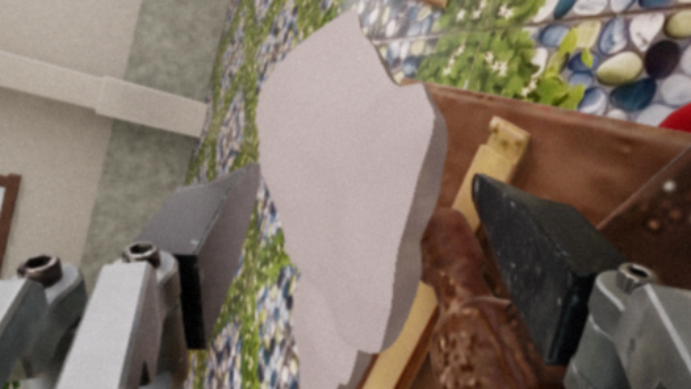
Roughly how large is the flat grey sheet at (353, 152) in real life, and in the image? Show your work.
Real size ≈ 12.2 cm
Edge pixels: (331, 21), (388, 347)
Size in the image = √((388 - 331)² + (347 - 21)²) = 331 px
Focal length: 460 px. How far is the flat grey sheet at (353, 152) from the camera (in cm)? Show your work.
Distance from the camera = focal length × real size / size in the image = 460 × 12.2 / 331 = 17.0 cm
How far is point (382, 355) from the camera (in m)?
0.224
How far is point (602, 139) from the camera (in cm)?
15.5
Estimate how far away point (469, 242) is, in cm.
17.2
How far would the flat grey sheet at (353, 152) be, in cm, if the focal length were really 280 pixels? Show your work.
Distance from the camera = focal length × real size / size in the image = 280 × 12.2 / 331 = 10.3 cm
